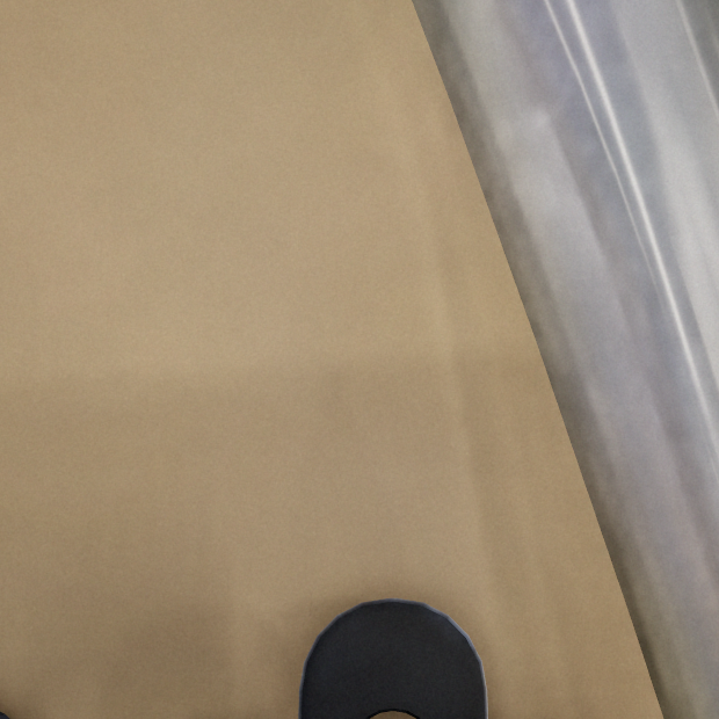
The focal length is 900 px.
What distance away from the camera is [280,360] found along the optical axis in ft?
0.403

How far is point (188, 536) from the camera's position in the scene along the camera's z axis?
0.118m

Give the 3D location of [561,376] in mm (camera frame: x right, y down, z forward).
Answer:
(30, 3, 133)

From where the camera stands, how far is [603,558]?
0.116 m

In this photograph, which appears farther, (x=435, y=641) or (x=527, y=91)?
(x=527, y=91)

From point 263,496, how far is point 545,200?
0.189 feet

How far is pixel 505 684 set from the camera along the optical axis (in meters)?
0.113

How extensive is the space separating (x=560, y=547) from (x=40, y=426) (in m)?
0.071

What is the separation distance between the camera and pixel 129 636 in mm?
115

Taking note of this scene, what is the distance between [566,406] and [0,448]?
0.080 metres

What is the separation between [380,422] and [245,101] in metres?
0.051

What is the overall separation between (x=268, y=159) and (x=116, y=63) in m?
0.027

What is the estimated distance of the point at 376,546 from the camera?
0.383 ft

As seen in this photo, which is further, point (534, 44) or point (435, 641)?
point (534, 44)

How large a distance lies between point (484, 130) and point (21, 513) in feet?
0.289

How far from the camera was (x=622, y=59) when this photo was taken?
0.116 metres

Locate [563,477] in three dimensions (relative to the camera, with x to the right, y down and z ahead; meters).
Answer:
(0.027, 0.016, 0.118)

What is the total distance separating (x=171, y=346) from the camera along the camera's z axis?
12.4 cm

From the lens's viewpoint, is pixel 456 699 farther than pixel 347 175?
No

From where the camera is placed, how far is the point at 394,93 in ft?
0.431

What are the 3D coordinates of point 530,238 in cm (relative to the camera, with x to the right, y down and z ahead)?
(2.6, -1.8, 13.5)
